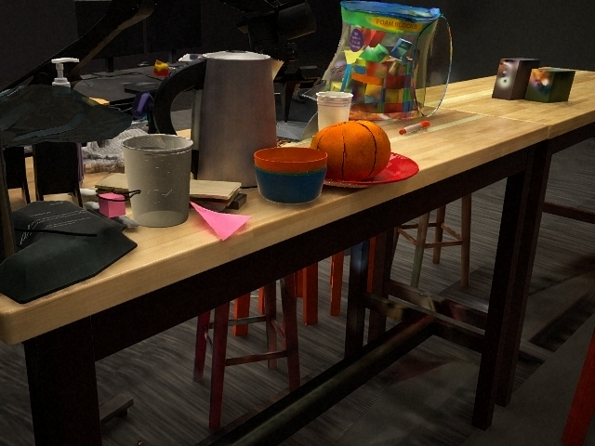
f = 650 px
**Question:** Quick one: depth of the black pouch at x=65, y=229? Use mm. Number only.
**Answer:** 816

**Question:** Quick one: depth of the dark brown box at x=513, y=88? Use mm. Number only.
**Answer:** 2154

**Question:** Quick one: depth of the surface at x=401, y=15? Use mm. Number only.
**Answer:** 1617

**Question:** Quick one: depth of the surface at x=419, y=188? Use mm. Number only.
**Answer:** 1300

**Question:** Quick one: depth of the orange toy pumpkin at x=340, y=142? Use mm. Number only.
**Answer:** 1128

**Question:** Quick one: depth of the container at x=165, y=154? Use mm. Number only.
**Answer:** 872

